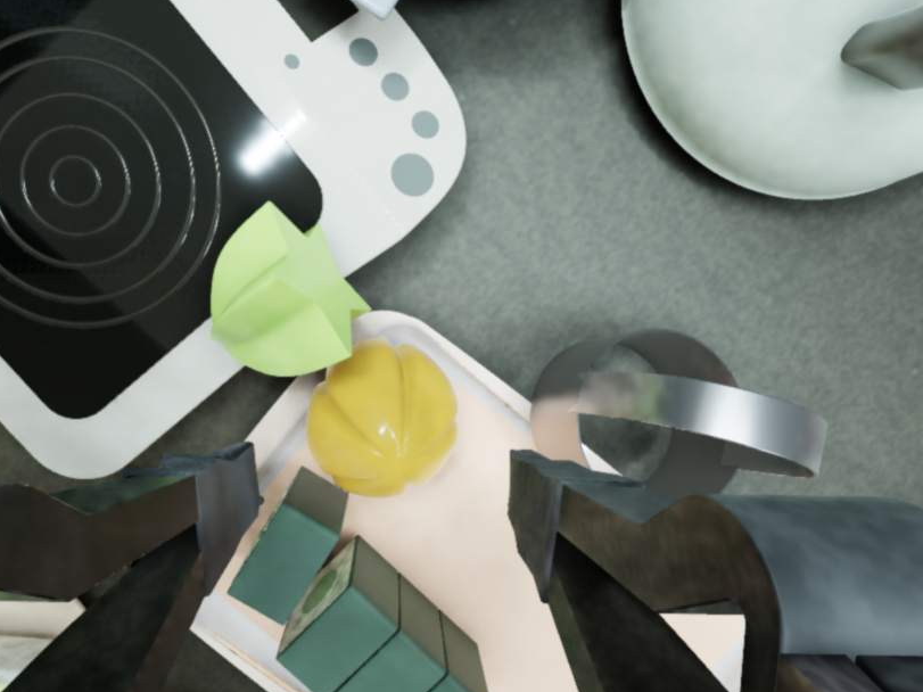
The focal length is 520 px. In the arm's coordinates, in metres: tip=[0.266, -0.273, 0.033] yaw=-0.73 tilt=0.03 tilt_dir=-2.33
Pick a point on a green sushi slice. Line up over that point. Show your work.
Green sushi slice: pixel (340, 620)
Where the gripper would land: (386, 447)
Offset right in the picture ≈ -0.015 m
Offset up in the picture ≈ -0.062 m
Picture right, in the arm's axes = (cos(yaw), sin(yaw)) = (cos(-0.73), sin(-0.73)) = (0.745, -0.667)
Picture up, in the arm's axes = (-sin(yaw), cos(yaw)) = (0.667, 0.745)
Move = offset right × picture right + offset up × picture up = -0.015 × (0.745, -0.667) + (-0.062) × (0.667, 0.745) = (-0.053, -0.036) m
Goal = tip + move = (0.266, -0.273) + (-0.053, -0.036) = (0.213, -0.309) m
Distance to move = √((-0.053)² + (-0.036)²) = 0.064 m
Lined up before the move (within 0.02 m)? 0.064 ≥ 0.02, so no
